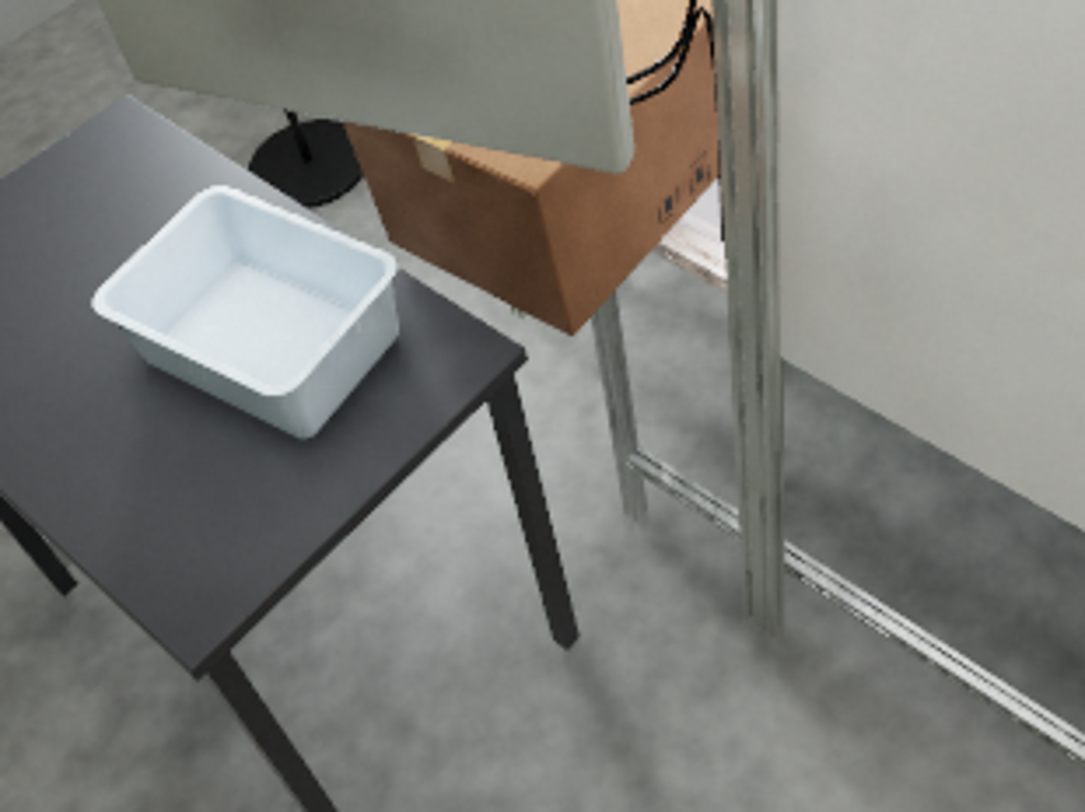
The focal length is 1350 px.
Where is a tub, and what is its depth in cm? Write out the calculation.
Pixel: (285, 334)
Edge pixels: (143, 245), (373, 360)
Apparent size = √((373 − 143)² + (360 − 245)²) = 257 px
Actual size ≈ 30.7 cm
Distance from the camera = focal length × actual size / apparent size = 1350 × 30.7 / 257 = 161.3 cm
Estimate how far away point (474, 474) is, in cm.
235.8
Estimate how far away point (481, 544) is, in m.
2.263
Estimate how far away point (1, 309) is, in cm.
170.3
